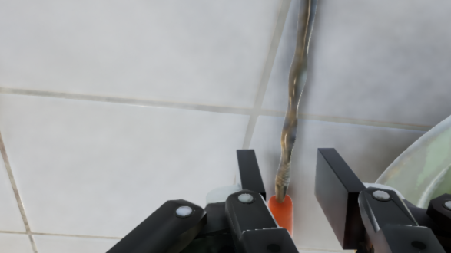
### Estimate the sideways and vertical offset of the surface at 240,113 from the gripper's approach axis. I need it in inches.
Left: 0.7 inches and up: 0.8 inches

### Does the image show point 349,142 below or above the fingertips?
Above

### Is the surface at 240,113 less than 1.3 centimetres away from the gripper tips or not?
No

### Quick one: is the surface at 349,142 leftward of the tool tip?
No

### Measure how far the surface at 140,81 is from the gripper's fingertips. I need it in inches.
2.7 inches

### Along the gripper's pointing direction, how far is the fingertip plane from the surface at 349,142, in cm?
2.2 centimetres

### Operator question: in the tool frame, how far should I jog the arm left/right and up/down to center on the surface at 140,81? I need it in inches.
Left: 2.3 inches and up: 1.4 inches

